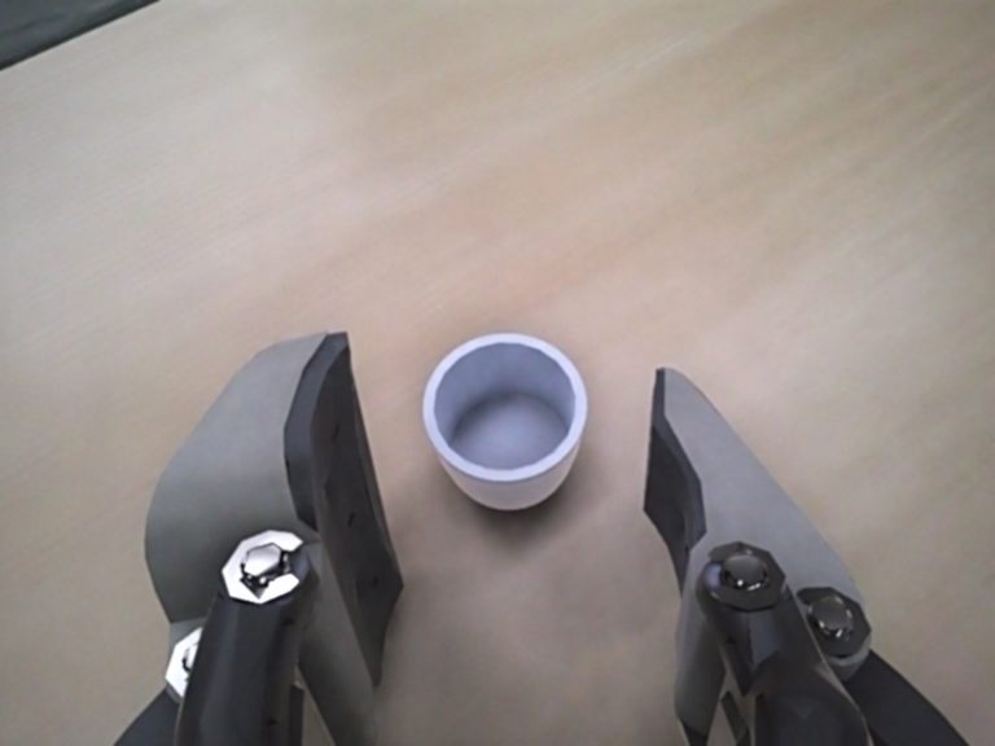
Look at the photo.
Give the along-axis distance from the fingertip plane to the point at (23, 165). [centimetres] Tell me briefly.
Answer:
The point at (23, 165) is 9.1cm ahead.
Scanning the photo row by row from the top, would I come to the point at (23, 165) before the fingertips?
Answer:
Yes.
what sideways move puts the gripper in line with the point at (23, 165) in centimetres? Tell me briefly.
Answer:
Estimate: 12.8cm to the left.
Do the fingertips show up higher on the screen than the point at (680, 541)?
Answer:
Yes.
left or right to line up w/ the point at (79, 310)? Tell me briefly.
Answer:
From what I can see, left.
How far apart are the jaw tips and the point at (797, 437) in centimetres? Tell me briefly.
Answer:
My estimate: 6.2cm.
